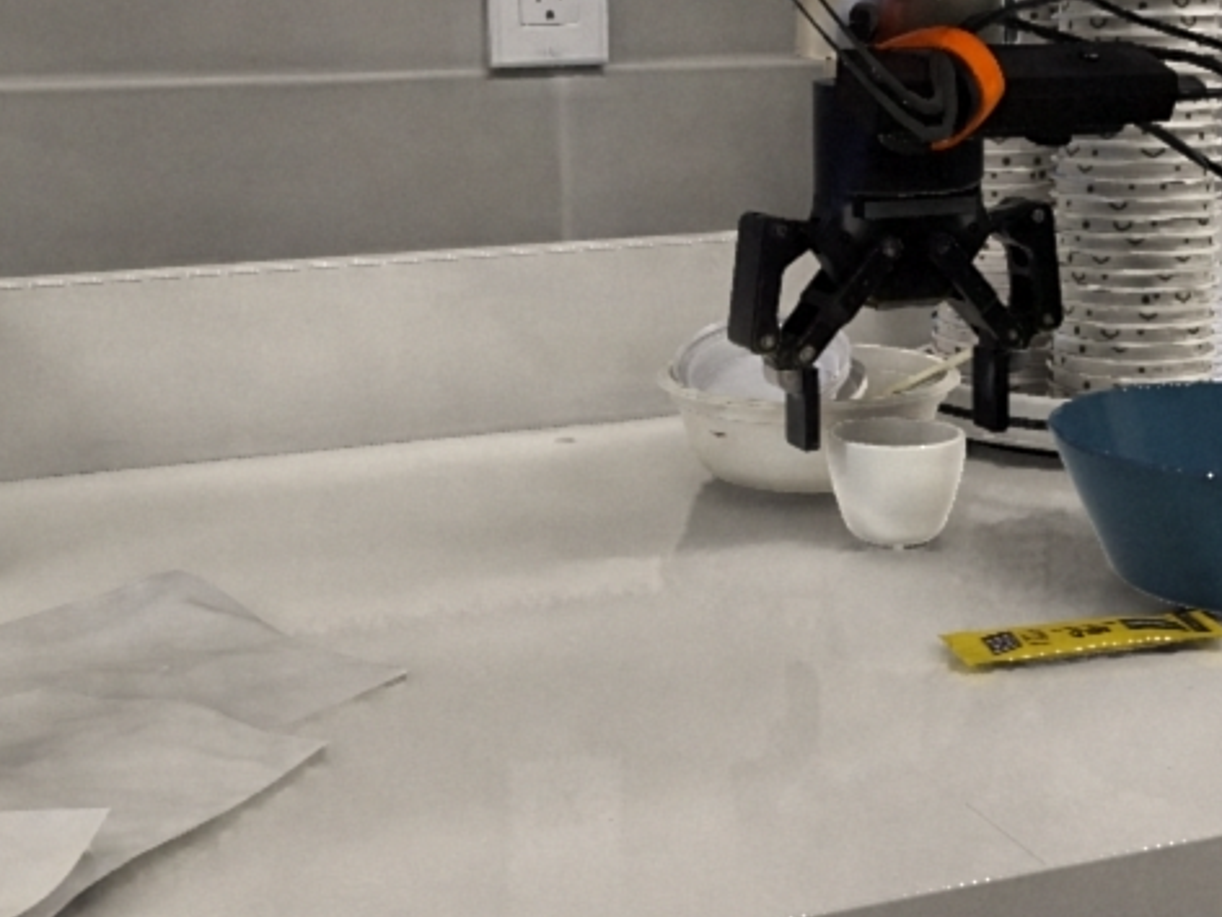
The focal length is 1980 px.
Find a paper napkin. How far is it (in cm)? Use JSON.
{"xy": [211, 667], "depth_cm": 73.8}
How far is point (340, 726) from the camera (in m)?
0.692
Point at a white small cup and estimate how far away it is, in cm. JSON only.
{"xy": [904, 506], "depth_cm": 87.4}
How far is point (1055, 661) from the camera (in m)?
0.746
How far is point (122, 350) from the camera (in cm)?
104.6
